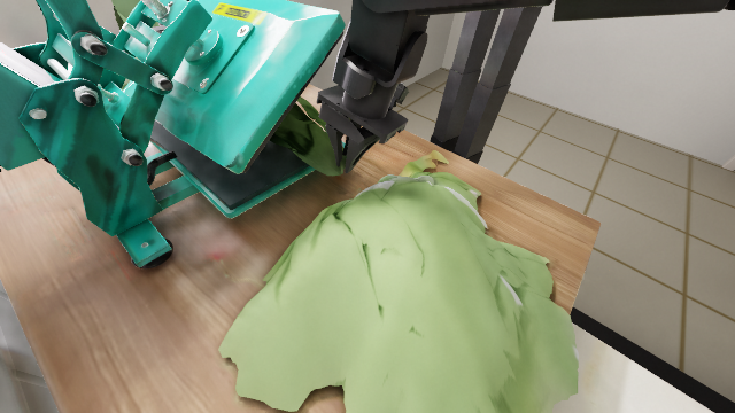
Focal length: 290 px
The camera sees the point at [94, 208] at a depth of 335 mm.
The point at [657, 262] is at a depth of 1359 mm.
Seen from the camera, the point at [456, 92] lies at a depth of 772 mm.
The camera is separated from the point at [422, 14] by 237 mm.
